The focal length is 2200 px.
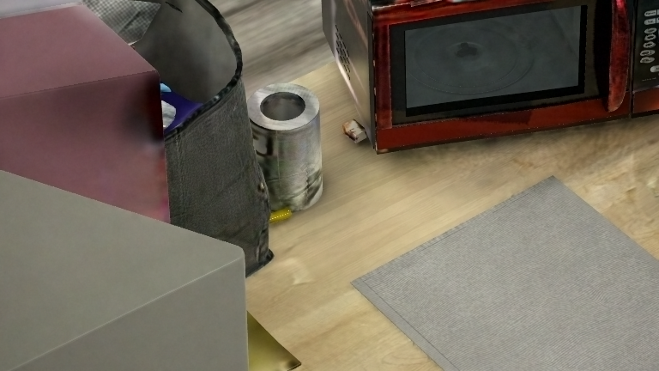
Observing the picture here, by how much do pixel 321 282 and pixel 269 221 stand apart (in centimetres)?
13.6

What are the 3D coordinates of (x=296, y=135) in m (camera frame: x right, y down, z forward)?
(-0.045, -0.069, 3.002)

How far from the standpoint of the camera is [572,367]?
112.31 inches

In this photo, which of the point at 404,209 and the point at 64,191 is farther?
the point at 404,209

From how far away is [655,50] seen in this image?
3119mm

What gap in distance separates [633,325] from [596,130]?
1.328ft

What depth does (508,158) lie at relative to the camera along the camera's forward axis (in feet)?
10.392

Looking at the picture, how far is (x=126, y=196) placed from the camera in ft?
8.027

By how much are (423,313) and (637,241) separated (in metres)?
0.329

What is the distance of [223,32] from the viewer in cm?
291.9

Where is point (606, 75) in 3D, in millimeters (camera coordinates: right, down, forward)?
(394, -157, 3132)

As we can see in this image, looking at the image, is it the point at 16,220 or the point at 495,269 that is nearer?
the point at 16,220

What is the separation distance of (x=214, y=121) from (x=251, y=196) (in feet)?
0.531

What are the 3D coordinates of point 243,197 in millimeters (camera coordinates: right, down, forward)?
(-115, 17, 2918)

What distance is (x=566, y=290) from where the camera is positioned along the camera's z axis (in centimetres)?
295.8

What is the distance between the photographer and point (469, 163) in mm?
3161

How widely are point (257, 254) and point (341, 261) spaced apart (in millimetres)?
116

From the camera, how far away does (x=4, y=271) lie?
2.120m

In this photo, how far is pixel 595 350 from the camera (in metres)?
2.873

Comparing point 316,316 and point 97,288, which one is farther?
point 316,316

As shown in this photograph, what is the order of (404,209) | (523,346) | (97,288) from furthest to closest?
(404,209)
(523,346)
(97,288)

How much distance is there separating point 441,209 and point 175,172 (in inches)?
18.48

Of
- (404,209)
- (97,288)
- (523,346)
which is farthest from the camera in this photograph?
(404,209)
